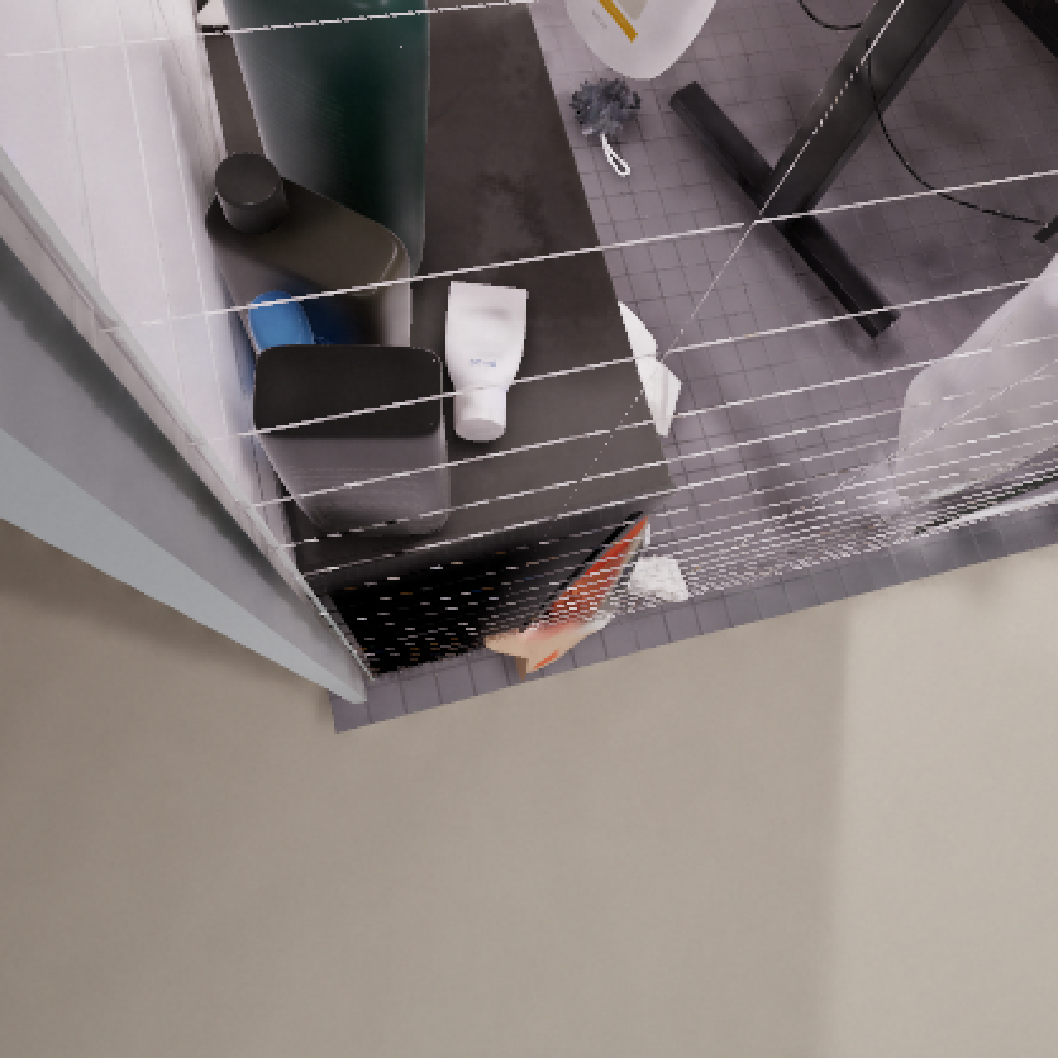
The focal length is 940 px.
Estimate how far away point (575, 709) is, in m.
1.449
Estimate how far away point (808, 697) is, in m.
1.509
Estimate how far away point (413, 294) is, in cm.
53.9
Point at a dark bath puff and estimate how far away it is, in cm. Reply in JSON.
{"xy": [603, 107], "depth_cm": 161.3}
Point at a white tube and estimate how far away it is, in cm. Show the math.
Location: (494, 335)
Opposite edges: (445, 335), (523, 342)
Span in the image = sqrt((523 - 445)^2 + (342 - 335)^2) = 78 px
Real span ≈ 4.3 cm
Distance from the camera = focal length * real span / span in the image = 940 * 4.3 / 78 = 51.8 cm
